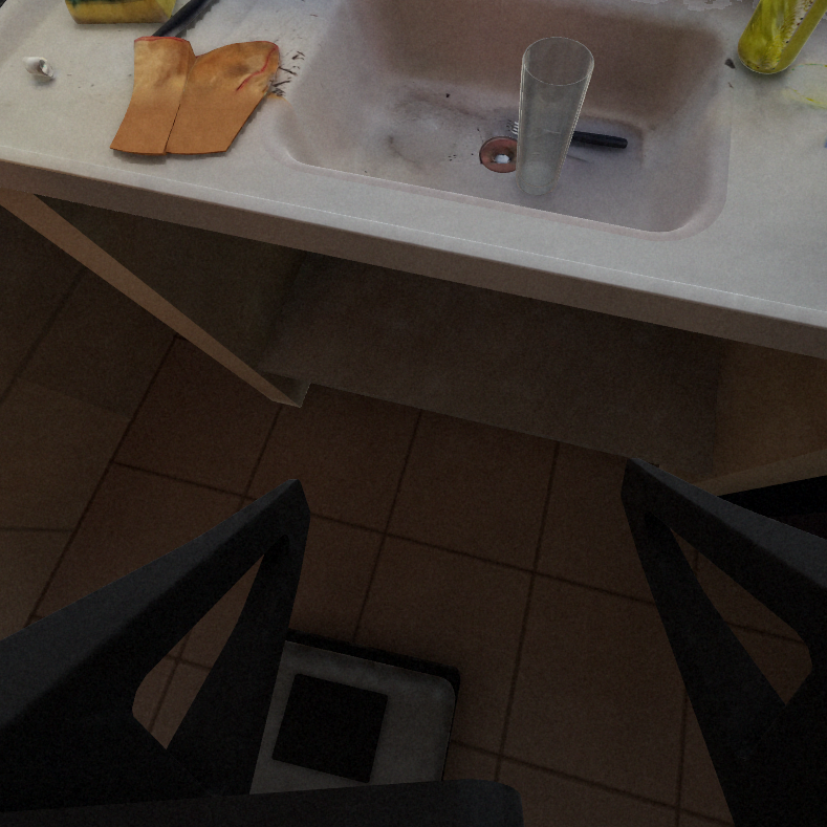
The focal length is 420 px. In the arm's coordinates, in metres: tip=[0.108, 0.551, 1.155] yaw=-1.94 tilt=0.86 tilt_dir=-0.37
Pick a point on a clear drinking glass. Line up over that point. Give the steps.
Clear drinking glass: pixel (553, 108)
Going straight down, the gripper lands at: (469, 537)
Offset right in the image ~ 0.108 m
Offset up in the image ~ 0.382 m
Image right, in the arm's axes = (cos(yaw), sin(yaw)) = (cos(-1.94), sin(-1.94)) = (-0.361, -0.933)
Image up, in the arm's axes = (-sin(yaw), cos(yaw)) = (0.933, -0.361)
Move = offset right * image right + offset up * image up = 0.108 * (-0.361, -0.933) + 0.382 * (0.933, -0.361) = (0.317, -0.239) m
Goal = tip + move = (0.108, 0.551) + (0.317, -0.239) = (0.425, 0.312) m
Length of the move = sqrt(0.317**2 + (-0.239)**2) = 0.397 m
Lined up already (within 0.02 m)? 0.397 >= 0.02, so no
